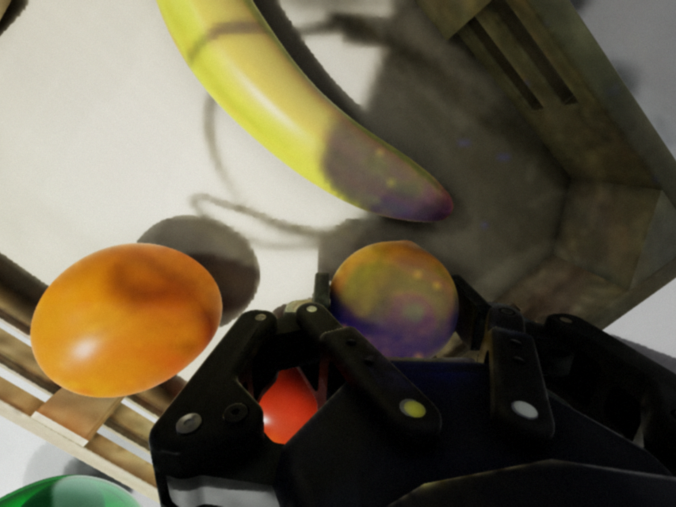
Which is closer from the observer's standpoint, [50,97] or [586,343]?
[586,343]

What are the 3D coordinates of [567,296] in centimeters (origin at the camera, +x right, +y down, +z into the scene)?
(11.2, 2.1, 15.8)

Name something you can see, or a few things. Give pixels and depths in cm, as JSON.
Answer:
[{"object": "orange fruit", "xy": [151, 328], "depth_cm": 12.4}, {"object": "yellow banana", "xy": [311, 128], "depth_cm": 12.3}]

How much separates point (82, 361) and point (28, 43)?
150mm

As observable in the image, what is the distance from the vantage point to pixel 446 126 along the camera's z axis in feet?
0.53

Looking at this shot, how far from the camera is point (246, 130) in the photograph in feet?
0.43

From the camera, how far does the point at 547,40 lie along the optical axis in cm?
11.1

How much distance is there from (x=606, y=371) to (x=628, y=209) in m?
0.08

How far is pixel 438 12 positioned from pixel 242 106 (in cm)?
9.3

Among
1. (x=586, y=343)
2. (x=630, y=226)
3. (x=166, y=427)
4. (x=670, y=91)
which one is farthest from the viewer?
(x=670, y=91)

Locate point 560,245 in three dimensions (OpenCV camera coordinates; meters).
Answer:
(0.122, -0.004, 0.179)

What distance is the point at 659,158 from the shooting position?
0.12 m

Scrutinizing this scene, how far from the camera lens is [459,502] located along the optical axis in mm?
37

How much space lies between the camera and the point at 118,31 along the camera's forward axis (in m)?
0.14

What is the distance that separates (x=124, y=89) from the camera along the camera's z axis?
15.1 cm

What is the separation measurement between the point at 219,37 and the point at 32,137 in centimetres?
12.3

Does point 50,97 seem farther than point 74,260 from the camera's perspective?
No

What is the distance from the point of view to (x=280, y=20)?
0.14 meters
